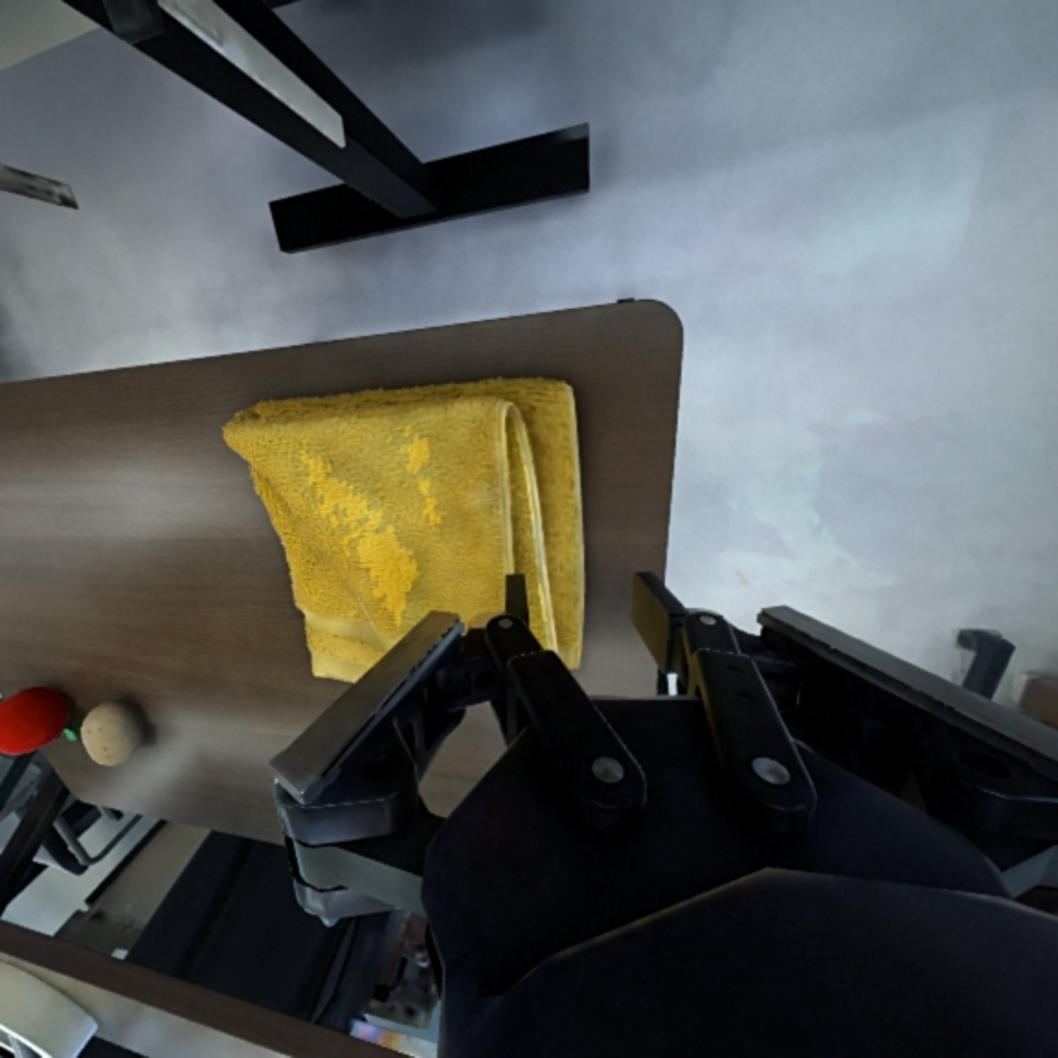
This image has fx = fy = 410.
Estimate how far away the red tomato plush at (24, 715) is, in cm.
37.0
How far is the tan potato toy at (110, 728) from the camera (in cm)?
37.6
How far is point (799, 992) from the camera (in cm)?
2.8
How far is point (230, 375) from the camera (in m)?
0.223
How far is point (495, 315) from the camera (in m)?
0.826
